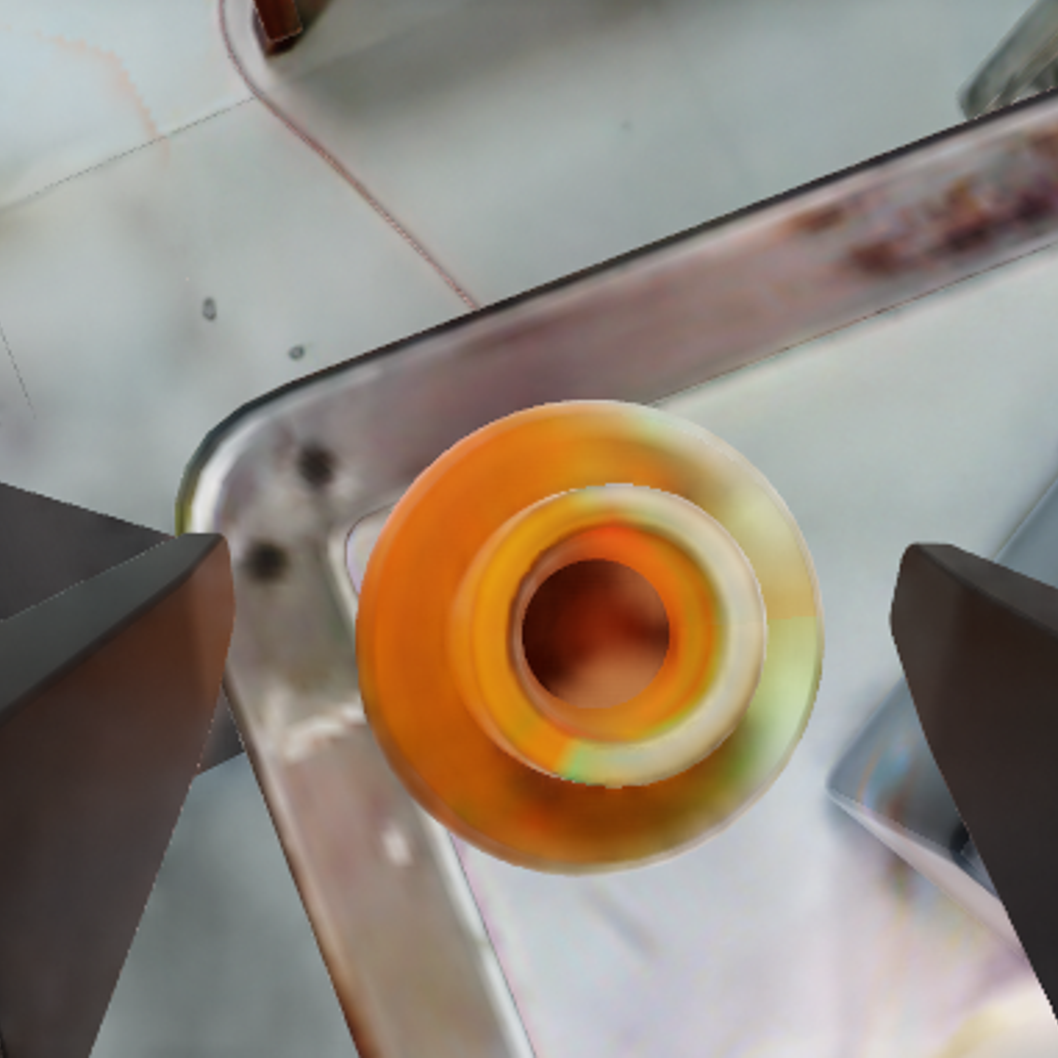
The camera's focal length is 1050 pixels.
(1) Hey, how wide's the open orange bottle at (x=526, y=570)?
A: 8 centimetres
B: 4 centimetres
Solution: B
